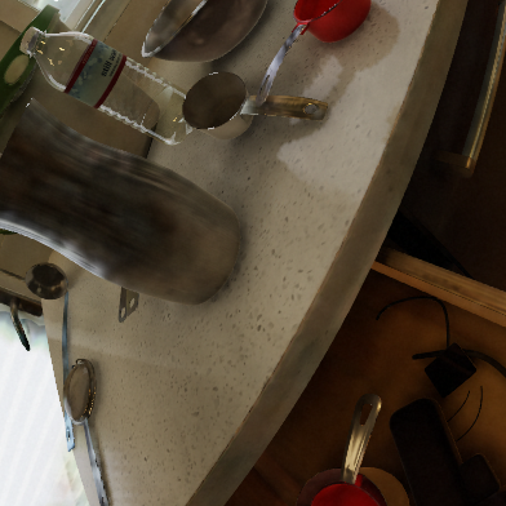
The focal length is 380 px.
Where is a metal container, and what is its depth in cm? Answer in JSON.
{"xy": [56, 165], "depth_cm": 18.4}
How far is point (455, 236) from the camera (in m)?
0.29
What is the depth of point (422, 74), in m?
0.20
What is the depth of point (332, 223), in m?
0.20
